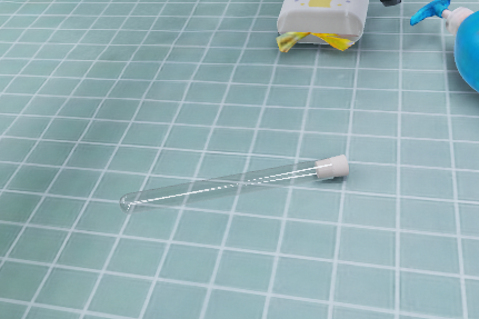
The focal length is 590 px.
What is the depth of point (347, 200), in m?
0.52
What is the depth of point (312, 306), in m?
0.45
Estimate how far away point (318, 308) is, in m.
0.44
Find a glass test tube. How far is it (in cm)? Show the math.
Pixel: (269, 176)
Endpoints: (119, 205), (333, 167)
Size in the image = √((333 - 119)² + (205 - 167)²) = 217 px
Actual size ≈ 19.6 cm
Depth = focal length × actual size / size in the image = 590 × 19.6 / 217 = 53.3 cm
